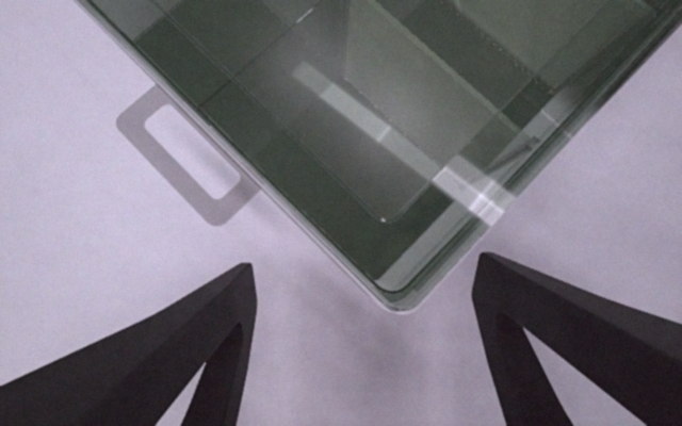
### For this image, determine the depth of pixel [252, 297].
~0.092 metres

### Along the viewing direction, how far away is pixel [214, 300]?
~0.066 metres

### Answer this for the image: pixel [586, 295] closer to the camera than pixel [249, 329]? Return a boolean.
true

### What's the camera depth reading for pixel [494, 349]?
~0.082 metres

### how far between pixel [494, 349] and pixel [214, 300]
~0.060 metres

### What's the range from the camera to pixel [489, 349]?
~0.085 metres

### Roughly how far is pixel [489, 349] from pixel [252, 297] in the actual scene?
~0.057 metres

